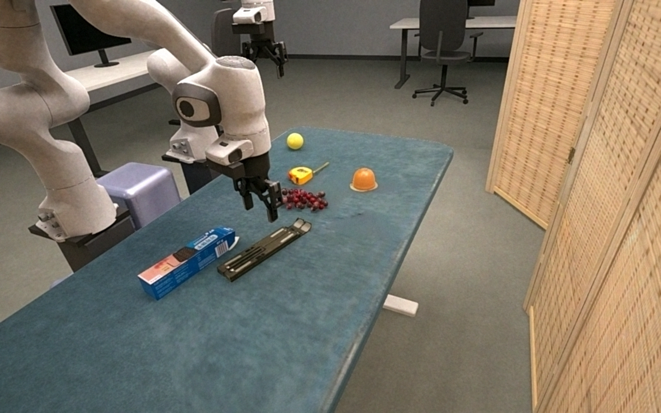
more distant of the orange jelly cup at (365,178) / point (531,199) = Point (531,199).
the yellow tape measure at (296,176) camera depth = 47.2 inches.
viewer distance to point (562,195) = 51.9 inches.
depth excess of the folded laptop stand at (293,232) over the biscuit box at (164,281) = 6.2 inches.
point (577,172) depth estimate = 48.9 inches.
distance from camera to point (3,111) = 31.1 inches.
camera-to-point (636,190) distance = 29.1 inches.
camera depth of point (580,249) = 41.5 inches.
